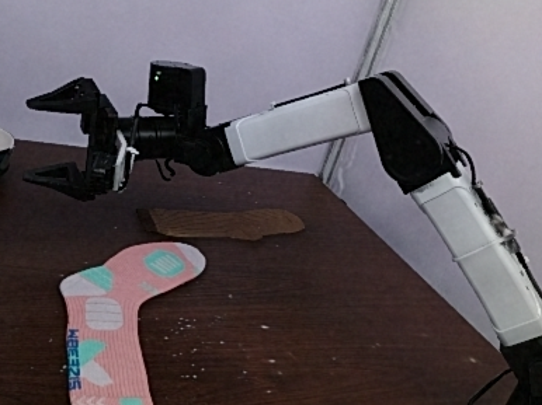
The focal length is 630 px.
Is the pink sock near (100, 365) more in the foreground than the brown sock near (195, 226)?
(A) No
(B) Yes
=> (B) Yes
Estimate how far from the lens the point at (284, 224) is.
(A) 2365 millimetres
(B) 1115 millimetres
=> (B) 1115 millimetres
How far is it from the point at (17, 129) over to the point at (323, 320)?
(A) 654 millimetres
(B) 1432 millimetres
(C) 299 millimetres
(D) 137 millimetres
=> (A) 654 millimetres
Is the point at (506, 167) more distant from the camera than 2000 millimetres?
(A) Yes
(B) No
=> (B) No
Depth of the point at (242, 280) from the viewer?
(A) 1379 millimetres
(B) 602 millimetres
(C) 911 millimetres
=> (C) 911 millimetres
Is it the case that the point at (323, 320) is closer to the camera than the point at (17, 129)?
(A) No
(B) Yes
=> (B) Yes
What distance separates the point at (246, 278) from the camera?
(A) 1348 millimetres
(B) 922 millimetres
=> (B) 922 millimetres
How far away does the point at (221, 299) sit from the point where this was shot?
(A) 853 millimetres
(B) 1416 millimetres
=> (A) 853 millimetres
